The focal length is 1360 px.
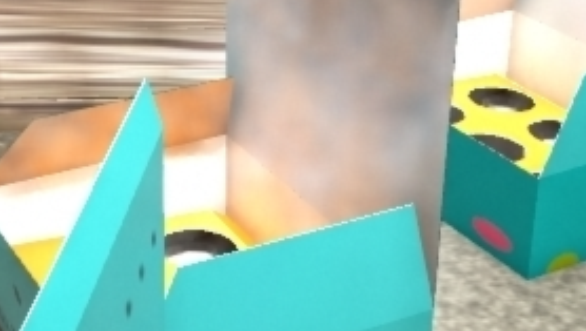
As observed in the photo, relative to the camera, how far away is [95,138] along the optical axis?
69.3 centimetres

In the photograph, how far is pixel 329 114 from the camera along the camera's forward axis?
0.645 m

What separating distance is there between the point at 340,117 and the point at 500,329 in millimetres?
147

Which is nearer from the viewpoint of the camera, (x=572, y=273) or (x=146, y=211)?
(x=146, y=211)

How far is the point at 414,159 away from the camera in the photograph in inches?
23.17

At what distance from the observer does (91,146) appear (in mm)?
698

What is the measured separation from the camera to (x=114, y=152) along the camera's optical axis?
37.1cm

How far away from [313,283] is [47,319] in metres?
0.267

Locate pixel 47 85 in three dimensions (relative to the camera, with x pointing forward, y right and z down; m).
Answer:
(0.881, -0.161, -0.052)

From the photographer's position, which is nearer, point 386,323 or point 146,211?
point 146,211

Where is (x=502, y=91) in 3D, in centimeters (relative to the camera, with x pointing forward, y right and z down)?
(95.3, 14.4, -5.1)

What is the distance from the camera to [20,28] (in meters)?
0.874

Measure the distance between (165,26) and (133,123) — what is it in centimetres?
50.1

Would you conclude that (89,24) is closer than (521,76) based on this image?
Yes

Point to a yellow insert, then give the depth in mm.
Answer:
(173, 228), 738 mm

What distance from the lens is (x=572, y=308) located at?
2.355ft

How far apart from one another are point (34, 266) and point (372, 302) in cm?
19.6

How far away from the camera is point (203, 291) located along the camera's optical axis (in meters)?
0.539
